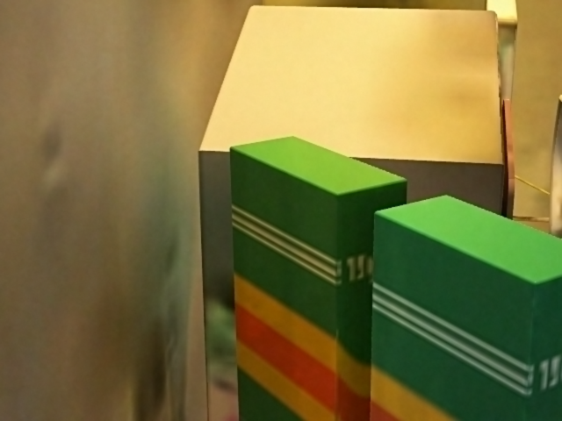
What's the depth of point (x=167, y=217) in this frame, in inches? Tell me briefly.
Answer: Estimated at 19.2 inches.
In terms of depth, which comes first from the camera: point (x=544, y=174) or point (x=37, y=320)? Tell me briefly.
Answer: Point (x=37, y=320).
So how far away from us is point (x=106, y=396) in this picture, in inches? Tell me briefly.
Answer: 16.0 inches.
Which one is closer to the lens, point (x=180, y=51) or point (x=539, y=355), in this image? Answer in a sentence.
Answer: It looks like point (x=539, y=355) is nearer.
